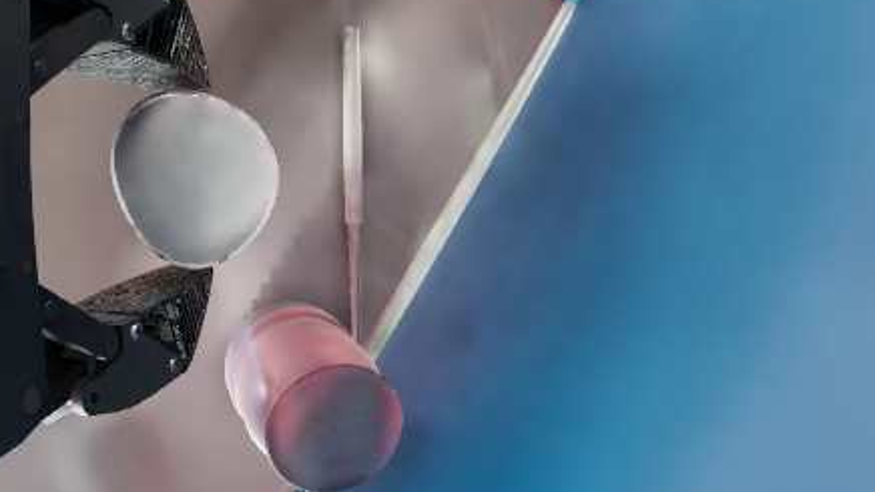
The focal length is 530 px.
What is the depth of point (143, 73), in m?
0.14
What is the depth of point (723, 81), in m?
0.18
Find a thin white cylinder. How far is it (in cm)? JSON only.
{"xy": [350, 145], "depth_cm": 27.4}
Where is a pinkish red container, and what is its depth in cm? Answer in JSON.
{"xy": [330, 412], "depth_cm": 21.0}
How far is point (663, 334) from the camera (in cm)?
16.0
